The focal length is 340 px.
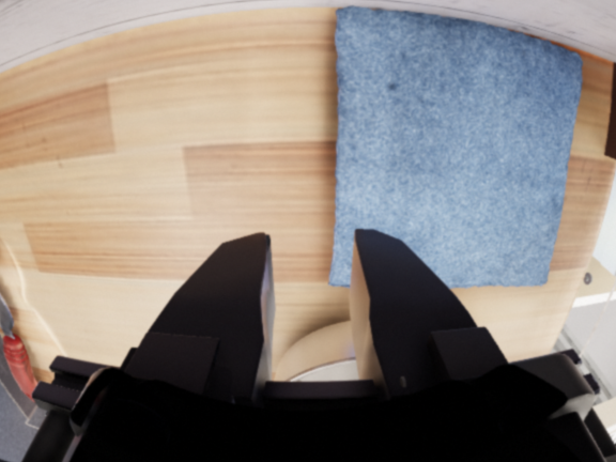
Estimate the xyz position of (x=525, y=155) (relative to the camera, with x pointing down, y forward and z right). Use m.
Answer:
(-0.031, 0.115, 0.088)

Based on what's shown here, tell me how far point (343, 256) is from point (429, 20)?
94 mm

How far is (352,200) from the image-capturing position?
0.123 metres

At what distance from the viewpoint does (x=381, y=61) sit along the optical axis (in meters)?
0.102

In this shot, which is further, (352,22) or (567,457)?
(352,22)

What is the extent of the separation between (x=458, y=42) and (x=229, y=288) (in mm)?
109

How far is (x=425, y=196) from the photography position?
0.121 metres

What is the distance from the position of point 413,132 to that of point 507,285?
8.6 centimetres

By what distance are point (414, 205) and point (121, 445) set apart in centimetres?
12.1

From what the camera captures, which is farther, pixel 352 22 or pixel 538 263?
pixel 538 263

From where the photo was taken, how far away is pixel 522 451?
13 mm

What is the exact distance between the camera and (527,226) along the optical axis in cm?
12.6

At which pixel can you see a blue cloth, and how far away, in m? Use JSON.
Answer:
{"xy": [445, 129], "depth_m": 0.113}

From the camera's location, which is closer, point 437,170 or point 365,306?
point 365,306

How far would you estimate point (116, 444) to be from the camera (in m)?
0.017

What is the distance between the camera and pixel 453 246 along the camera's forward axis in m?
0.131

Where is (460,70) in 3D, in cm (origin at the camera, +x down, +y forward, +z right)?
(-5.8, 10.3, 5.5)

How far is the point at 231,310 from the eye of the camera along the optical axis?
0.053 m
